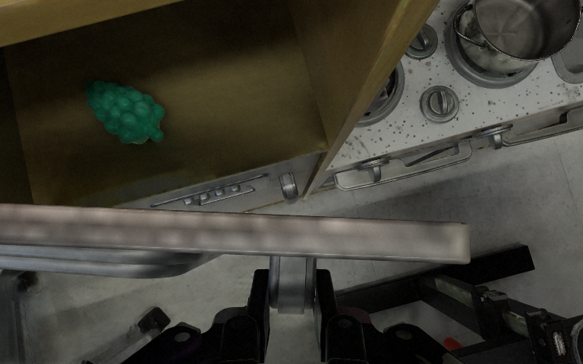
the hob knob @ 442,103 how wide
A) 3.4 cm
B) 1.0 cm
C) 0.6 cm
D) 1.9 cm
A
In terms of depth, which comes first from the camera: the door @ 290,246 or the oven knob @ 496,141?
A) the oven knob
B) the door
B
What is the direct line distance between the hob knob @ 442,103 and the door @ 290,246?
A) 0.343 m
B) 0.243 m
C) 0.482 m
C
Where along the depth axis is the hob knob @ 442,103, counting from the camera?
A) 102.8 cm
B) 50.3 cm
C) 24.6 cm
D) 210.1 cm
B
